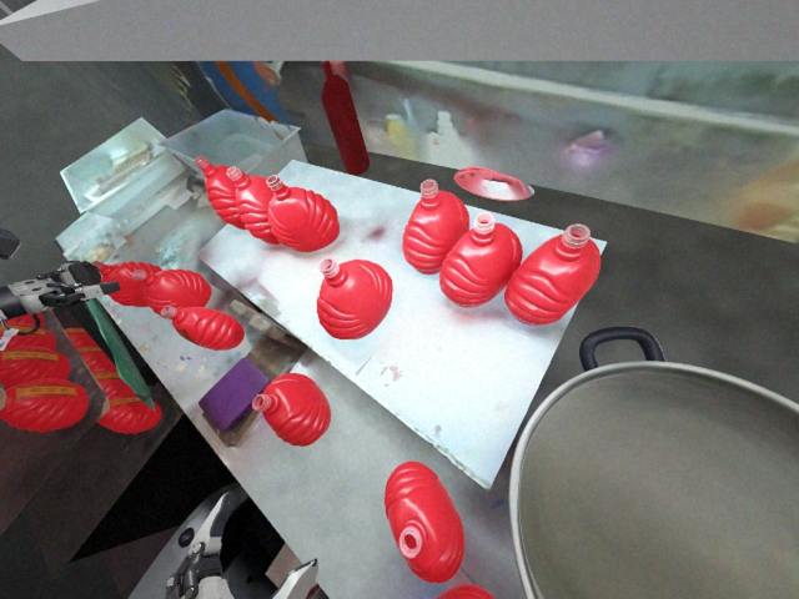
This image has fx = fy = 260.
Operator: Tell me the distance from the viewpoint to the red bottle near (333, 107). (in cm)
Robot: It's roughly 68.6 cm from the lens.
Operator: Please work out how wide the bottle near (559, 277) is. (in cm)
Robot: Close to 8.4 cm.
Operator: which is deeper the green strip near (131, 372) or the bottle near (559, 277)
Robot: The green strip is the farther one.
